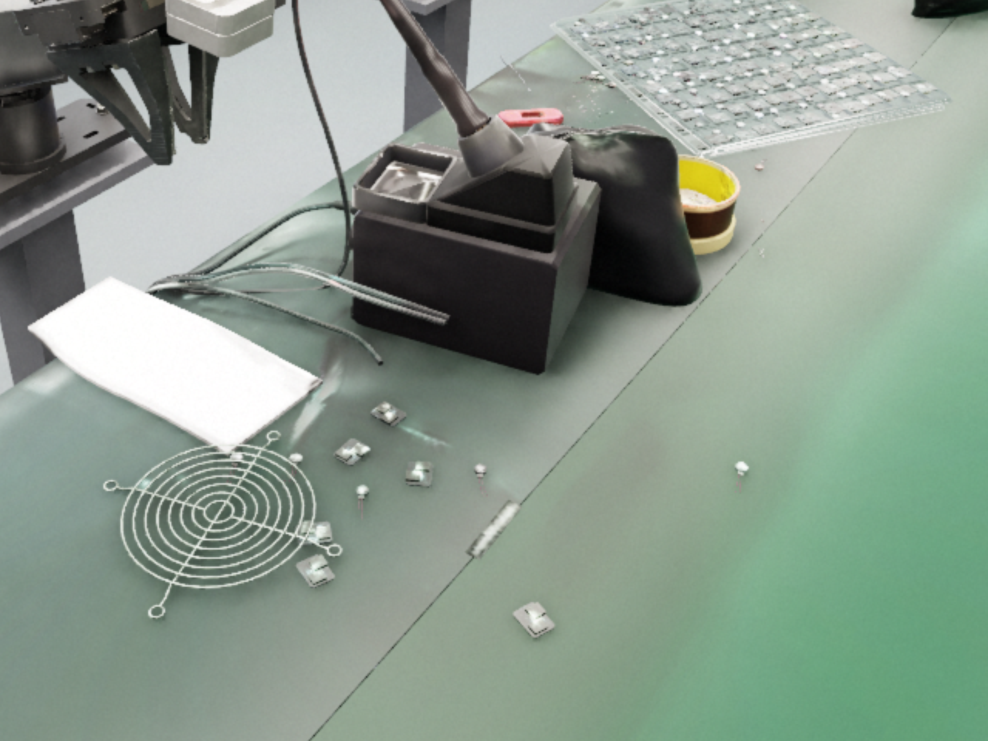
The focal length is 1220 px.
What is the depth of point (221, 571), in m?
0.695
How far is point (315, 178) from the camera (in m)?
2.459
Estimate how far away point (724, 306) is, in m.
0.919
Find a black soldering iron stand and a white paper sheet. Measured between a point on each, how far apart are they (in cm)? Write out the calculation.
Black soldering iron stand: at (510, 209), depth ≈ 79.2 cm
White paper sheet: at (249, 389), depth ≈ 81.6 cm
Difference across the image ≈ 21.0 cm
Depth difference = 81.6 - 79.2 = 2.4 cm
Total distance = √(difference across the image² + depth difference²) = √(21.0² + 2.4²) = 21.1 cm
